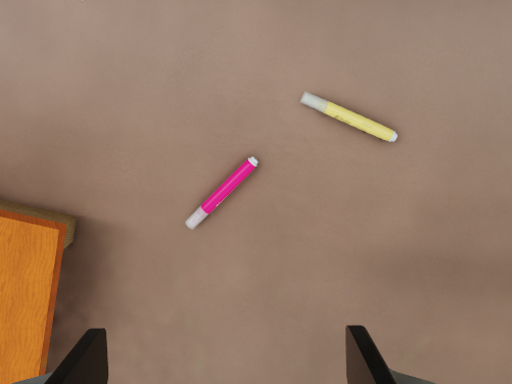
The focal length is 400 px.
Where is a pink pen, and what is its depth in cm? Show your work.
Location: (238, 173)
Endpoints: (204, 210), (255, 159)
Span in pixels = sqrt((255 - 204)**2 + (210 - 159)**2) = 72 px
Real span ~ 10.0 cm
Depth = focal length * real span / span in pixels = 400 * 10.0 / 72 = 55.6 cm
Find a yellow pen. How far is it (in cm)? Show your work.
Location: (382, 131)
Endpoints: (327, 107), (396, 138)
Span in pixels = sqrt((396 - 327)**2 + (138 - 107)**2) = 76 px
Real span ~ 9.9 cm
Depth = focal length * real span / span in pixels = 400 * 9.9 / 76 = 52.1 cm
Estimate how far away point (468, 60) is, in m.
0.516
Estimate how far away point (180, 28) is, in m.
0.532
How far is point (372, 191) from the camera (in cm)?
55.2
